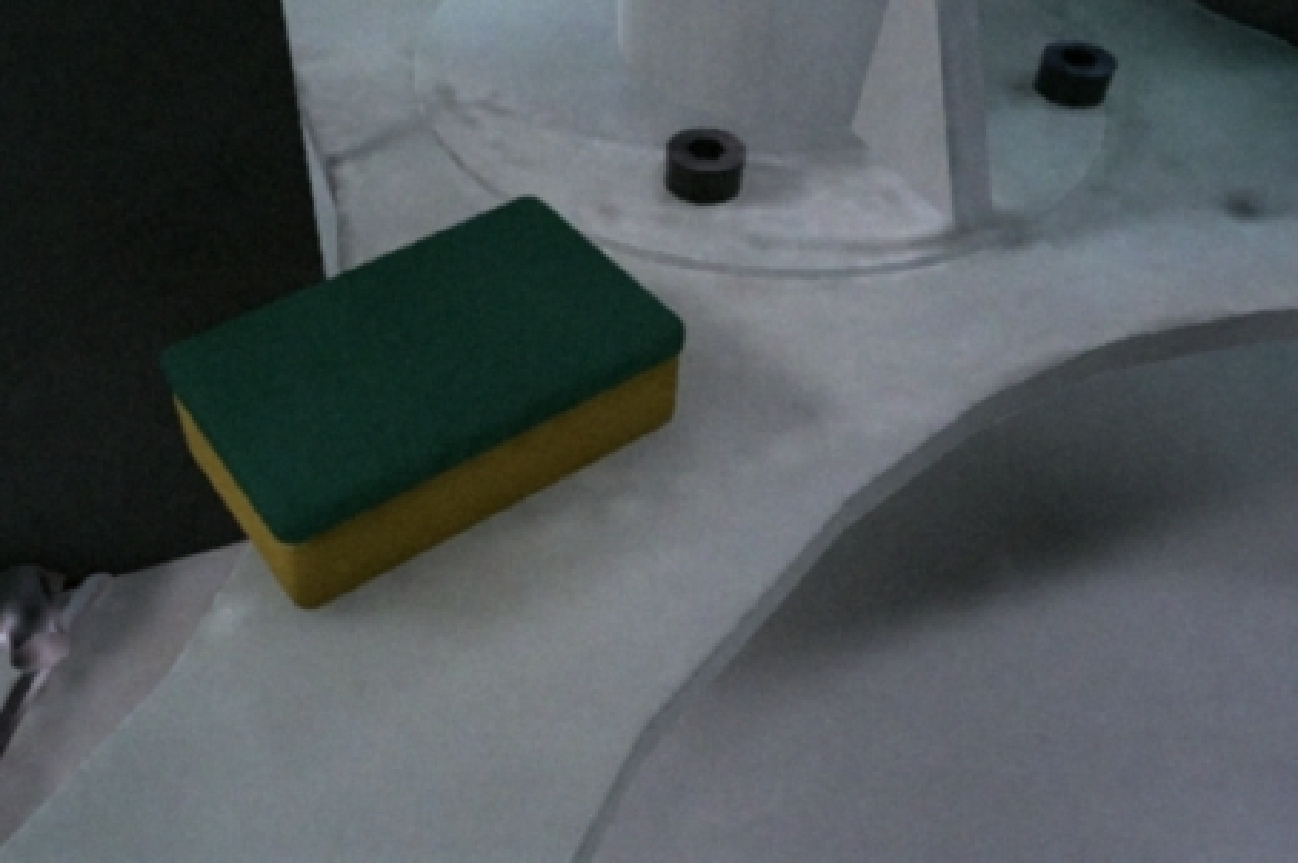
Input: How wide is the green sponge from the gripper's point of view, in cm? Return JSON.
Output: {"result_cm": 6.9}
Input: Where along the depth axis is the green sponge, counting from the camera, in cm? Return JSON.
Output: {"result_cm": 27.8}
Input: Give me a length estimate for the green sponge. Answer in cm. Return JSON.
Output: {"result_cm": 10.5}
